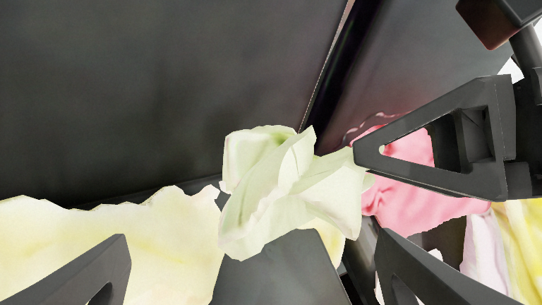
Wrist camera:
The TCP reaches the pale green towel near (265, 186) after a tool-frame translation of 0.6 centimetres to the right, 2.9 centimetres down and 7.8 centimetres forward.
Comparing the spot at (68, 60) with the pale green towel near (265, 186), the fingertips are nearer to the pale green towel near (265, 186).
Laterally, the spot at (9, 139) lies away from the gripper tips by 20.0 centimetres to the left.
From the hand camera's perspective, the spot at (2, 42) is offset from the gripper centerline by 3.5 centimetres up.
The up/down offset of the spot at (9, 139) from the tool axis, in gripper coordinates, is 4.2 centimetres down.
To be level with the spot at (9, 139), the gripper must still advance 17.2 centimetres.
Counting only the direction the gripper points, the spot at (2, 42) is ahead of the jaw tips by 16.4 centimetres.
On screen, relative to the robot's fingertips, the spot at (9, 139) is higher.
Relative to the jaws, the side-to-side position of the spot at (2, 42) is 17.2 centimetres to the left.
